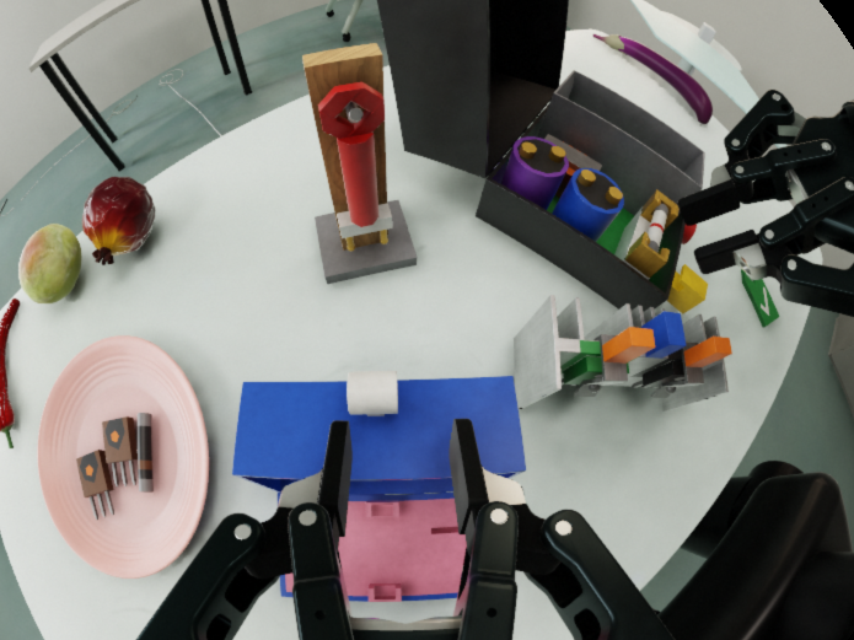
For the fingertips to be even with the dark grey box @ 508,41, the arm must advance 31.0 cm.
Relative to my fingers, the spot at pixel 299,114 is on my left.
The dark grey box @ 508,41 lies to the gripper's right.
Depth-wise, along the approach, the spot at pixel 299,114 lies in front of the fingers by 34.3 cm.
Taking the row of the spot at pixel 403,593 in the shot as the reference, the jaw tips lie above it.
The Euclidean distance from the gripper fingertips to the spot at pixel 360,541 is 11.6 cm.
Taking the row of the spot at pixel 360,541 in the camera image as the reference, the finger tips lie above it.
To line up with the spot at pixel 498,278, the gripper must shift right.
